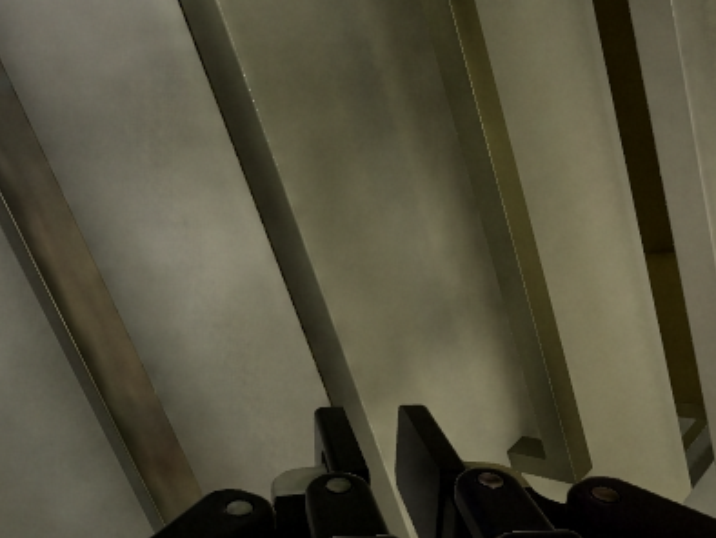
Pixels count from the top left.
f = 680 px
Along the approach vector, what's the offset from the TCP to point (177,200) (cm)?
Around 5.9 cm
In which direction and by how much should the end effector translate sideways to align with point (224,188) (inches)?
1.5 in left
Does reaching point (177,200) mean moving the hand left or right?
Left
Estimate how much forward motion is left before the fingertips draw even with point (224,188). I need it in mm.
Around 70 mm
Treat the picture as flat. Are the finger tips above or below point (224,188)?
Below
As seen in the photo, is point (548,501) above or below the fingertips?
Below
